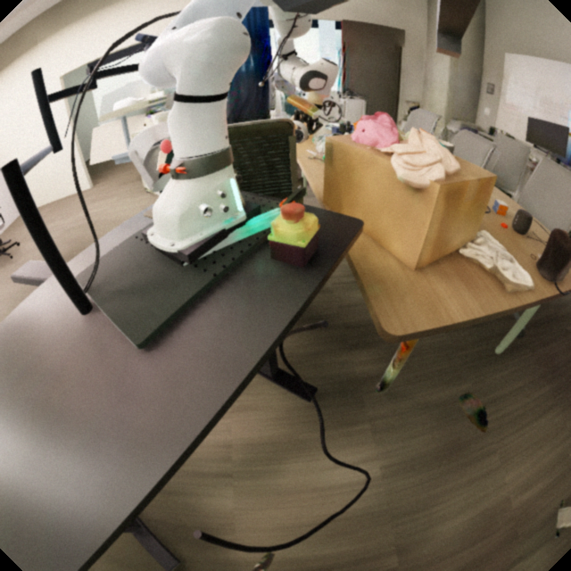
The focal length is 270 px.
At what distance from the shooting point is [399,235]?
0.685m

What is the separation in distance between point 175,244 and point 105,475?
38.7cm

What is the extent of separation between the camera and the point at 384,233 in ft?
2.419

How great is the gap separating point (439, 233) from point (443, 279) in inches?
5.08

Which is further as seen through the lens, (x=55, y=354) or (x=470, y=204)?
(x=470, y=204)

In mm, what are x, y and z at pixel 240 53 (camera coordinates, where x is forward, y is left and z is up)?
(289, 67, 344)

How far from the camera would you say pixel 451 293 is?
61.4 cm

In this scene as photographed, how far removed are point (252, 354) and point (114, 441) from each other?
227 mm

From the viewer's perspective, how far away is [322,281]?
1.506ft

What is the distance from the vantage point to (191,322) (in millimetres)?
398

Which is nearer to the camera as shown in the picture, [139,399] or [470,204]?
[139,399]

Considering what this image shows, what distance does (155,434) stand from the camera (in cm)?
26.8

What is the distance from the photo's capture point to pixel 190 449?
10.40 inches

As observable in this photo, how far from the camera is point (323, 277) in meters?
0.458

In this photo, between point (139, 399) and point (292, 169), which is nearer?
point (139, 399)

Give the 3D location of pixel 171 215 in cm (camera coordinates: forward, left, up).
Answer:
(42.9, 19.9, 12.3)

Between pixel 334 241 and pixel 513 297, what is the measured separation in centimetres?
58.5
